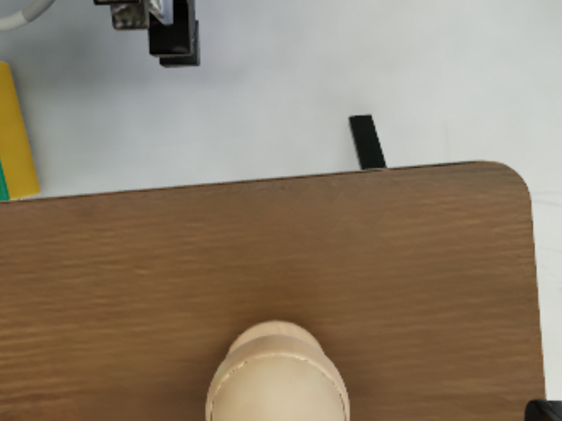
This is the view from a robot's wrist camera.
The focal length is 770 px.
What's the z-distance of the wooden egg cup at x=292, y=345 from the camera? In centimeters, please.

25.9

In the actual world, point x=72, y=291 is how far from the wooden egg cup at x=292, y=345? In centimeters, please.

10.1

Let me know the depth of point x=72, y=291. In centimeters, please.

30.8

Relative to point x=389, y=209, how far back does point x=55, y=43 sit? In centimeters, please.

68.0

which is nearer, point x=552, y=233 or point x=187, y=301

point x=187, y=301

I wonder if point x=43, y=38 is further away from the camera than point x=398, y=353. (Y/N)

Y

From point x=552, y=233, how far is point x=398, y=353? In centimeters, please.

77.2

